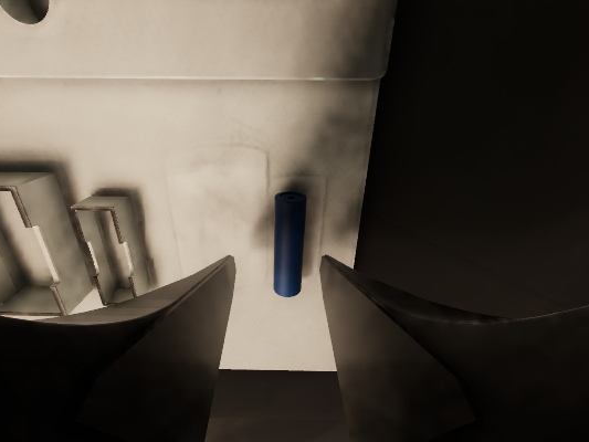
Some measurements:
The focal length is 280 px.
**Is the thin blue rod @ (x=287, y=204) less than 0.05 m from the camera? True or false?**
False.

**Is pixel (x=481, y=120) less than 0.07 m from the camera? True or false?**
False.

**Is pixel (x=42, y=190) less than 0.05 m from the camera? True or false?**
False.

